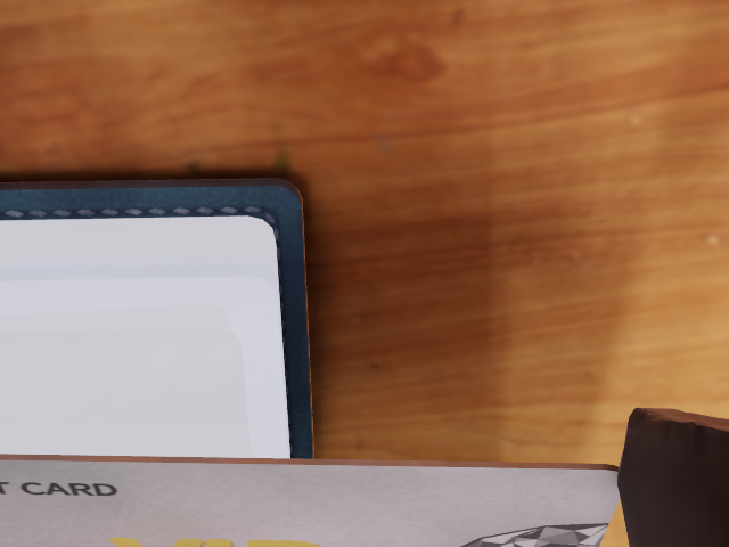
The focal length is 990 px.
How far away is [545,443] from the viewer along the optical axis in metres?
0.163

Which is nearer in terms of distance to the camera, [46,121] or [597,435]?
[46,121]

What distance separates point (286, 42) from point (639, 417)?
2.40 inches

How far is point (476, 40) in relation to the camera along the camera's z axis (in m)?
0.122

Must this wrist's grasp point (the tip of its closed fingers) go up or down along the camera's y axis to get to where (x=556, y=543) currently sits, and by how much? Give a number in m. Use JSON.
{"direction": "down", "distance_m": 0.022}

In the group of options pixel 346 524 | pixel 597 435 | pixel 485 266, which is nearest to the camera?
pixel 346 524

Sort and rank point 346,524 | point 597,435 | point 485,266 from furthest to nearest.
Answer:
1. point 597,435
2. point 485,266
3. point 346,524

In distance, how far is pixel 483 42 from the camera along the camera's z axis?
0.402 feet

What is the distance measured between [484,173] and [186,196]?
0.040 meters

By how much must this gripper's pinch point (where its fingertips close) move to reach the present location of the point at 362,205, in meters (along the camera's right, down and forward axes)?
(0.013, -0.021, 0.030)

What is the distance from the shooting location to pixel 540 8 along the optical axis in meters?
0.120

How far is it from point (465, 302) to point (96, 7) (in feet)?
0.214

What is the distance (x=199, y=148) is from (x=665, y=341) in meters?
0.076

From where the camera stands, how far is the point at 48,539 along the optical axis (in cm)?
12.5

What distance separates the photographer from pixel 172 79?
0.408 ft

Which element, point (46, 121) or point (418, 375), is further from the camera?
point (418, 375)

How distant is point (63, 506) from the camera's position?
11.8 centimetres

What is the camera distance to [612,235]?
0.140m

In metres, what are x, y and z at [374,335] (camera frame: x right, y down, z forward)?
(0.001, 0.009, 0.149)

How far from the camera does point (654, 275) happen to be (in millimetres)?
144

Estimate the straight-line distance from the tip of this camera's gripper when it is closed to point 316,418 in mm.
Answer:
54

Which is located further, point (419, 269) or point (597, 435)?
point (597, 435)

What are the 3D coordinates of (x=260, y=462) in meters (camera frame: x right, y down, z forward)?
(-0.012, 0.021, 0.110)

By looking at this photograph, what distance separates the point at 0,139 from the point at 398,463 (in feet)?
0.218

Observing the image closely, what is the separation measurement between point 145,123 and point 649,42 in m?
0.065

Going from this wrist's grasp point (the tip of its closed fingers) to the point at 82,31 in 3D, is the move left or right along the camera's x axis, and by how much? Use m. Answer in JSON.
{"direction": "left", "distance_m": 0.021}

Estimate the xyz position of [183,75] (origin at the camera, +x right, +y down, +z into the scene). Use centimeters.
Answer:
(-2.3, -2.5, 12.4)
